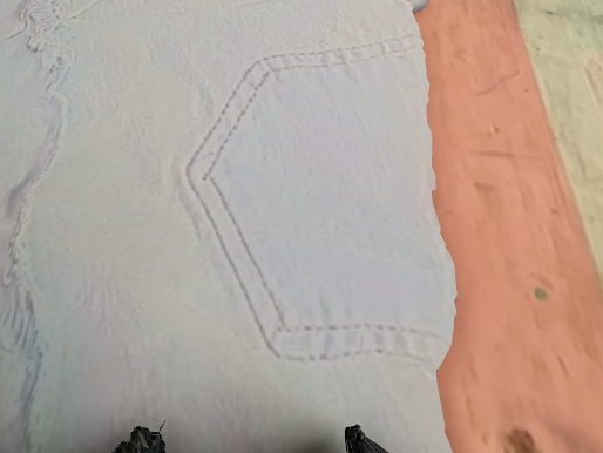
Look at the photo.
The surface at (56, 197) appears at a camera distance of 103 millimetres.
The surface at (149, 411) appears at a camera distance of 84 millimetres.
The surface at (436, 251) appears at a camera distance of 103 millimetres.
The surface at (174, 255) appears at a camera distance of 99 millimetres.
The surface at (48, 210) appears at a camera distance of 101 millimetres.
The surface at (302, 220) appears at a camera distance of 105 millimetres.
